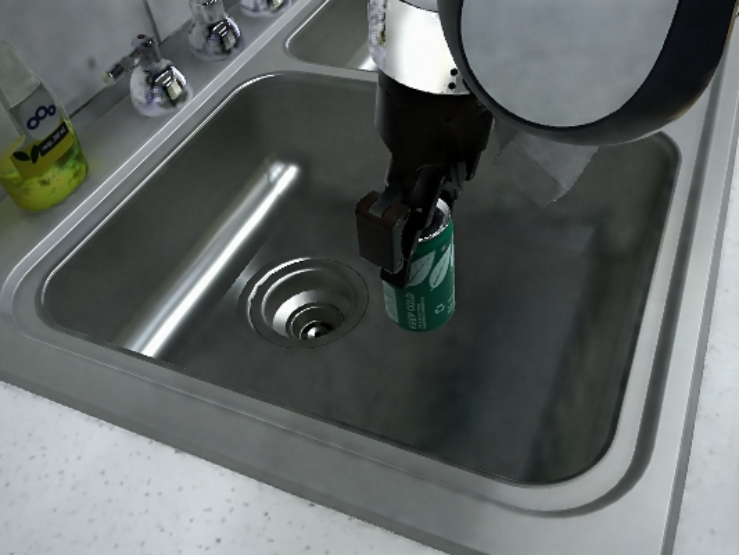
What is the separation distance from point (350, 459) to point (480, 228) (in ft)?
1.191

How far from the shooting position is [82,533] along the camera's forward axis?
14.67 inches

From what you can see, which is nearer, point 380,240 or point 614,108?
point 614,108

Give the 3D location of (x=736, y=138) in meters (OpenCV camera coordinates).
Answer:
(0.293, -0.111, 0.546)

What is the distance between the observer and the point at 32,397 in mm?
441

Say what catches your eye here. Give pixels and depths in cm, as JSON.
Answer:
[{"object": "dish soap bottle", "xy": [35, 146], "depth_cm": 53.3}, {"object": "faucet handle", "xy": [147, 56], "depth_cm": 63.0}]

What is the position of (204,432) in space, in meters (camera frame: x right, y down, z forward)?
(-0.097, 0.091, 0.403)

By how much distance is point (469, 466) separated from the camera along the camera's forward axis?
1.246 feet

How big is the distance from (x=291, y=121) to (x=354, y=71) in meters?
0.092

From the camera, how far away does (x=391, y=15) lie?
345mm

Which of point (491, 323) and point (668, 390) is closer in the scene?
point (668, 390)

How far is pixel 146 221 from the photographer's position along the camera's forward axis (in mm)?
609

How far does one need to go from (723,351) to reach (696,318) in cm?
2.5

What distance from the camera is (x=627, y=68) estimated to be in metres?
0.210

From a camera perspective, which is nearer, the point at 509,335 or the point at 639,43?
the point at 639,43

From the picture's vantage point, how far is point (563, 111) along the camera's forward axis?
228 millimetres

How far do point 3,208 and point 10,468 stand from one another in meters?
0.259

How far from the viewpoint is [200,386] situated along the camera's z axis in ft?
1.436
